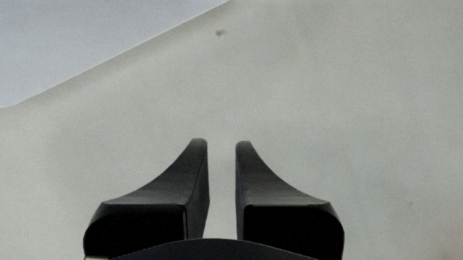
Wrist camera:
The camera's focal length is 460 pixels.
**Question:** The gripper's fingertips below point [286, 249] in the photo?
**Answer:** No

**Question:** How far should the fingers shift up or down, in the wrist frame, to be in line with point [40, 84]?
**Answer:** Up by 1.4cm

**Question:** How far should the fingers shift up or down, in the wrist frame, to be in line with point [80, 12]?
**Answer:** Up by 5.6cm

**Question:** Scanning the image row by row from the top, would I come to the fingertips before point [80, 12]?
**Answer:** No

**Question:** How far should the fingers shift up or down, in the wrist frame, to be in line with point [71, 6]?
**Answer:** Up by 5.9cm

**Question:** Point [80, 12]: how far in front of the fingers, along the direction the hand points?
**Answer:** 2.0cm

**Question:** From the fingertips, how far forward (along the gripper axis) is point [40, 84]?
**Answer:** 5.4cm

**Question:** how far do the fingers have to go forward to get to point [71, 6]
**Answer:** 1.6cm

